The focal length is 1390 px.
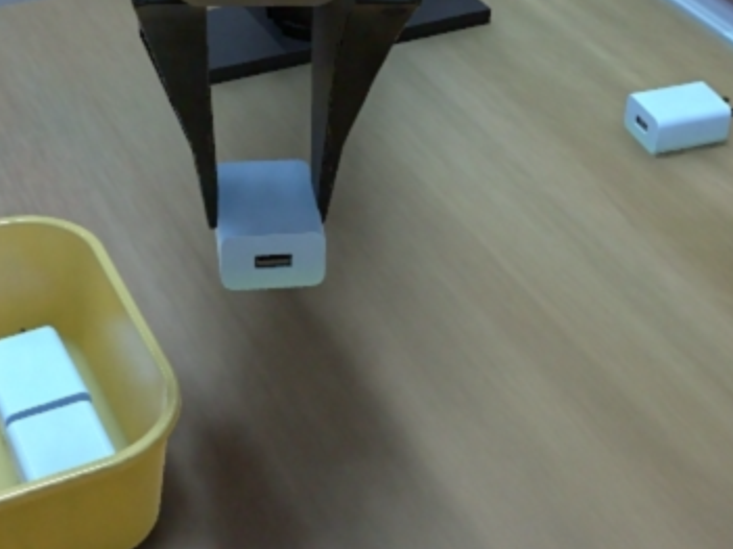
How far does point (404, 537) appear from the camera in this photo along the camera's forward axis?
55.3 centimetres

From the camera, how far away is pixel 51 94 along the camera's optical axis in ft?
2.690

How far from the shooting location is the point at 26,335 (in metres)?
0.607

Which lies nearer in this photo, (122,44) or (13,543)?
(13,543)

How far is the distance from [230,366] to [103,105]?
0.245 metres

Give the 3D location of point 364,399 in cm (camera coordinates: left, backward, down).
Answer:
(0.1, -61.6, 5.5)

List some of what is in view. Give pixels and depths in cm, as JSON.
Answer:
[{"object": "white plug", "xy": [9, 364], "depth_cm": 59.2}]

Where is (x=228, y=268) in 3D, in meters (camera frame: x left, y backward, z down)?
(0.047, -0.479, -0.002)

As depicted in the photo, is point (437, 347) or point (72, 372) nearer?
point (72, 372)

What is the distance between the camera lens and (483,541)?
1.809 ft

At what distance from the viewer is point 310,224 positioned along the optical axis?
47.9cm

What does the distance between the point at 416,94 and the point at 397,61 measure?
42 millimetres

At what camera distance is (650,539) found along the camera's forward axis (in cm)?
55.3

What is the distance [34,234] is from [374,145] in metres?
0.234

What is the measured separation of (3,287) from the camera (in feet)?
2.031

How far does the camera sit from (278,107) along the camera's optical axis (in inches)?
32.02

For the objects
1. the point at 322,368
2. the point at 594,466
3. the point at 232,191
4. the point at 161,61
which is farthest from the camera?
the point at 322,368

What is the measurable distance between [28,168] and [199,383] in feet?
0.665
